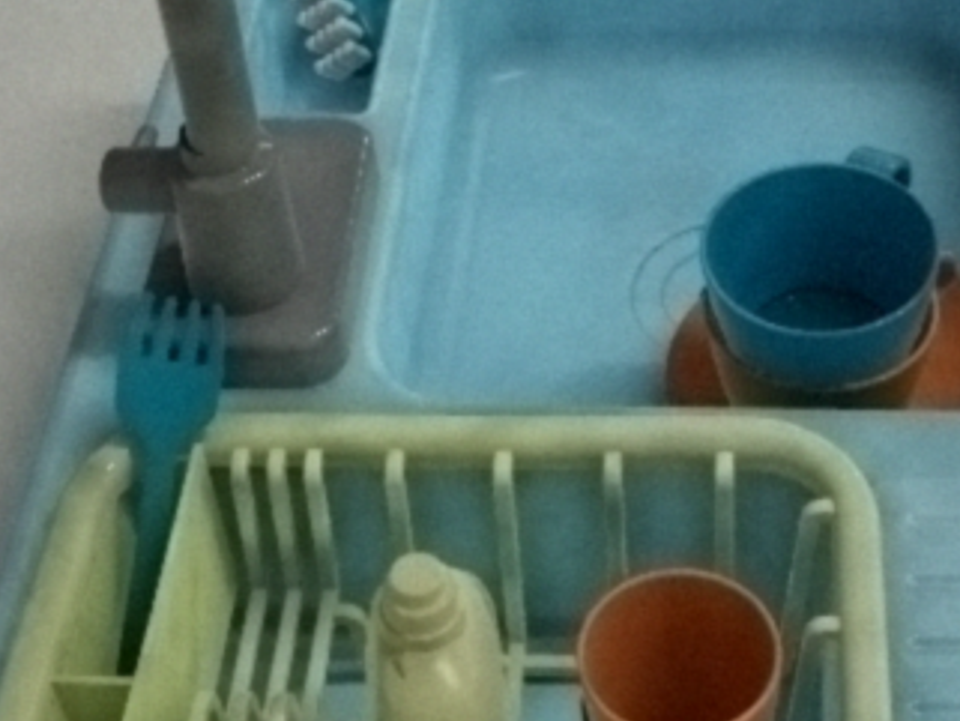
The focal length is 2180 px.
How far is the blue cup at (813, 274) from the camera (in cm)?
54.5
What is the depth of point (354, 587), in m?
0.53
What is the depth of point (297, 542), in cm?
51.1
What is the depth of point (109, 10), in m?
0.81
